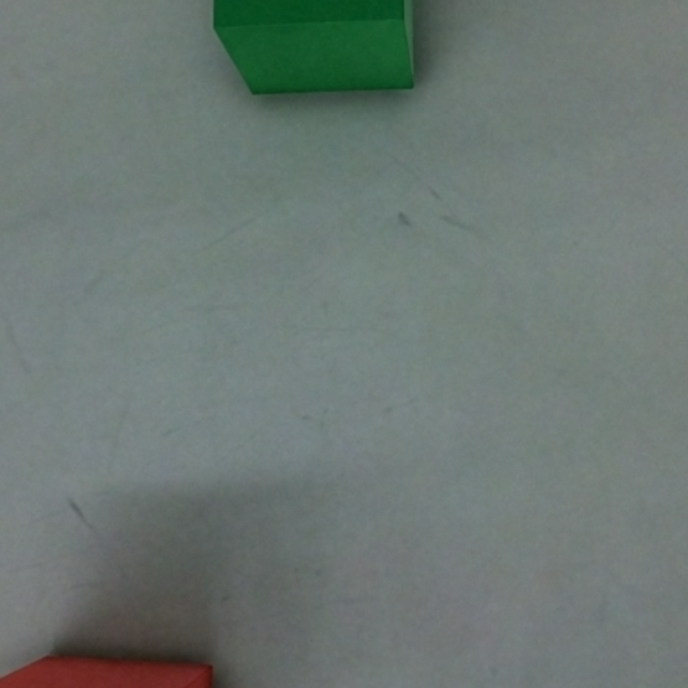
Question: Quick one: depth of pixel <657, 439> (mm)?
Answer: It's roughly 282 mm from the lens.

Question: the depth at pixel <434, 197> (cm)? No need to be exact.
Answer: Roughly 30 cm.

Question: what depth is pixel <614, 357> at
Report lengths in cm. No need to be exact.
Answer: 29 cm.

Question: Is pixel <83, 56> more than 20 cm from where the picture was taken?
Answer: yes

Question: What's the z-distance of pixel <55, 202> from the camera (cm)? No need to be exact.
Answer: It's 31 cm away.

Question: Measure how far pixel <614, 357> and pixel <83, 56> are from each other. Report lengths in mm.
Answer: Close to 189 mm.

